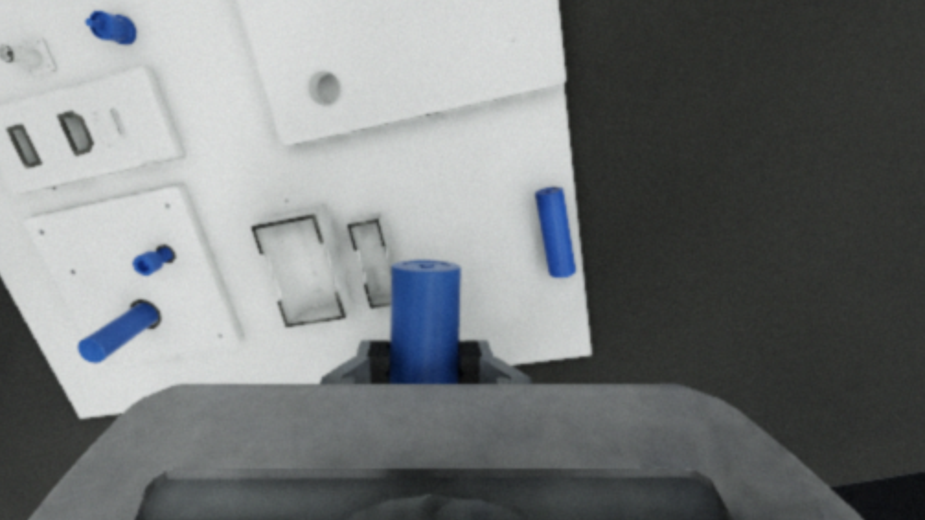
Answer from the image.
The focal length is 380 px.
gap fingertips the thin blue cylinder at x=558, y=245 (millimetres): 92
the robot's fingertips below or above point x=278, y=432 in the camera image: above
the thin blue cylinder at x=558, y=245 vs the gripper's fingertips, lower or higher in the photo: higher
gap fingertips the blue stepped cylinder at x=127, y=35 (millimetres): 230
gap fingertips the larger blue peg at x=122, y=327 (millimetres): 183
